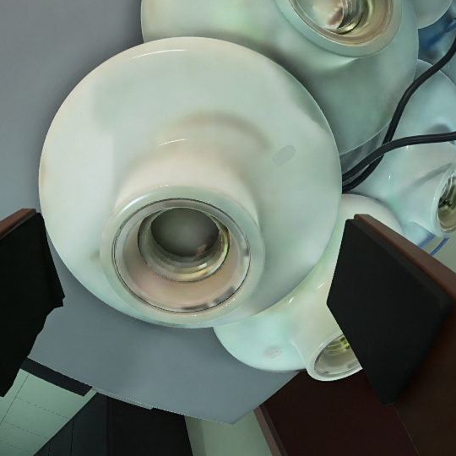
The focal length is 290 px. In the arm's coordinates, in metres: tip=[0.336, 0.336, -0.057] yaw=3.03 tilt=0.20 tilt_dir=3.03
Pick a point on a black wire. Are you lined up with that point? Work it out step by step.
Black wire: pixel (429, 137)
Spot straight below the gripper: (173, 208)
Offset right in the picture ≈ 0.103 m
Offset up in the picture ≈ 0.036 m
Picture right, in the arm's axes = (cos(yaw), sin(yaw)) = (cos(3.03), sin(3.03)) = (-0.994, 0.111)
Picture up, in the arm's axes = (-sin(yaw), cos(yaw)) = (-0.111, -0.994)
Move = offset right × picture right + offset up × picture up = 0.103 × (-0.994, 0.111) + 0.036 × (-0.111, -0.994) = (-0.106, -0.024) m
Target = tip + move = (0.336, 0.336) + (-0.106, -0.024) = (0.230, 0.312) m
Length of the move = √((-0.106)² + (-0.024)²) = 0.109 m
Lined up (within 0.02 m)? 0.109 ≥ 0.02, so no
